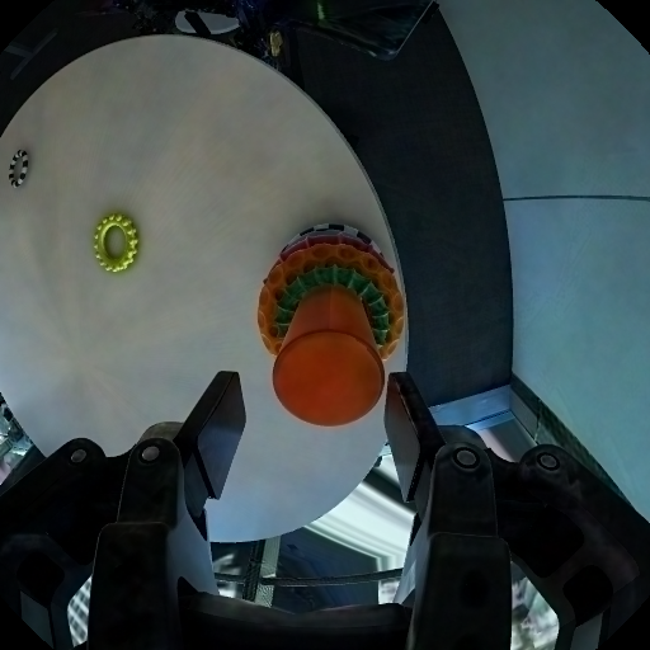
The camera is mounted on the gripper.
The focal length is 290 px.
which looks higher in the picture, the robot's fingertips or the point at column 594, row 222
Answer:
the point at column 594, row 222
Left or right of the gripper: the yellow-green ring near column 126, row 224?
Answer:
left
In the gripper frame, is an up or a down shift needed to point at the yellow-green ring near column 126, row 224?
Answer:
up
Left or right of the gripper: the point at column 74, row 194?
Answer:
left
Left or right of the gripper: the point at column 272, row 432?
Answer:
left
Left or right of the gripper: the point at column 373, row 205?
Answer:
right
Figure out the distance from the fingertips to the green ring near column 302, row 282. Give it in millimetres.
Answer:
67
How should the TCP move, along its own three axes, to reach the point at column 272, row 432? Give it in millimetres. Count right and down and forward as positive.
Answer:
(-63, 190, 198)
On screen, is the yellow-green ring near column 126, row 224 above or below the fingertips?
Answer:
above
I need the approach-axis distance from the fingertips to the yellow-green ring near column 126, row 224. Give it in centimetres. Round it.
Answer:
19
